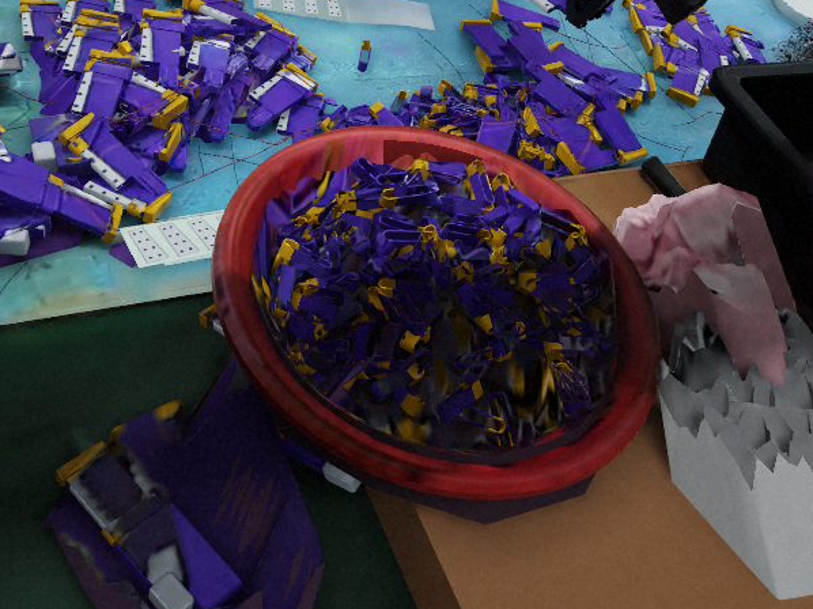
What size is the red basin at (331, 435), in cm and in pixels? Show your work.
Real size: about 31.9 cm
Opposite edges: (225, 207), (645, 417)
Apparent size = sqrt((645 - 225)^2 + (417 - 207)^2) = 470 px
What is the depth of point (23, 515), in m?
0.60
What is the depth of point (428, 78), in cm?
98.9
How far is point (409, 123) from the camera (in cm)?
91.2
